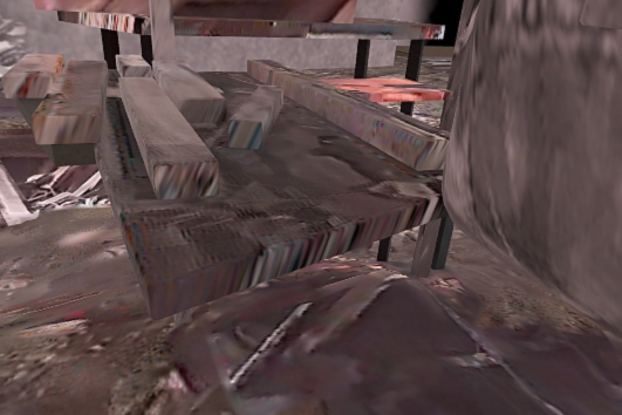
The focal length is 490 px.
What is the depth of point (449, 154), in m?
0.265
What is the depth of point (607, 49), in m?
0.172
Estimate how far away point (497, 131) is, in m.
0.226
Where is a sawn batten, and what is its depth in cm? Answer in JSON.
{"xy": [161, 124], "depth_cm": 41.2}
